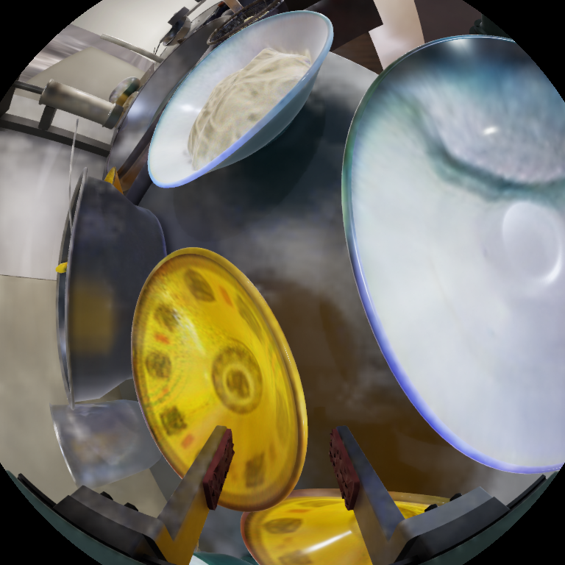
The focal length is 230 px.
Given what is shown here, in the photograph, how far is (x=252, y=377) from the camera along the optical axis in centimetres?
18.9

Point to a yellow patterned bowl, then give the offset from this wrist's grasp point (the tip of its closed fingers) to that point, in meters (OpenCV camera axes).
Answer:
(185,357), offset (-0.098, 0.000, 0.121)

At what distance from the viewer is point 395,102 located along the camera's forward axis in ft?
0.275

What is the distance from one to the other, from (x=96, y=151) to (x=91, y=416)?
1008mm

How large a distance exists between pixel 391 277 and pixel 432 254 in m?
0.039

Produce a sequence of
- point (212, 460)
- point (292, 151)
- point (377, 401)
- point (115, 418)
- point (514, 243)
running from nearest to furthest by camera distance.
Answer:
point (212, 460)
point (514, 243)
point (377, 401)
point (292, 151)
point (115, 418)

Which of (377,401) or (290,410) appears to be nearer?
(290,410)

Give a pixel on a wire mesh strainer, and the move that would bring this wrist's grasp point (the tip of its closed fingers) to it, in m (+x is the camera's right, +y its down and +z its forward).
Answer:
[232,31], offset (-0.082, -0.496, 0.122)

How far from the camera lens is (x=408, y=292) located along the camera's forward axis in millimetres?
86

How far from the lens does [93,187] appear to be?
0.672ft

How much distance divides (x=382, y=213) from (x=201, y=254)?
0.352ft

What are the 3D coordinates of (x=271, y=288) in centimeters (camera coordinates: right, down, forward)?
(-0.9, 0.5, 19.8)

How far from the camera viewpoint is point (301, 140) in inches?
7.63

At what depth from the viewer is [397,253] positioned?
90 mm

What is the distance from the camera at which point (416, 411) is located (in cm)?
12.5

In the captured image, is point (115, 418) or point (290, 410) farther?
point (115, 418)

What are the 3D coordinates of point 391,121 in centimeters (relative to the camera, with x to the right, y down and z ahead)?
(5.5, -8.1, 8.8)

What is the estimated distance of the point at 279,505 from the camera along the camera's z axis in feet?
0.340

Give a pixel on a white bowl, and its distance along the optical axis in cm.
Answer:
(172, 163), 21.2 cm

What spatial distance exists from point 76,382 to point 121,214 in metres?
0.211
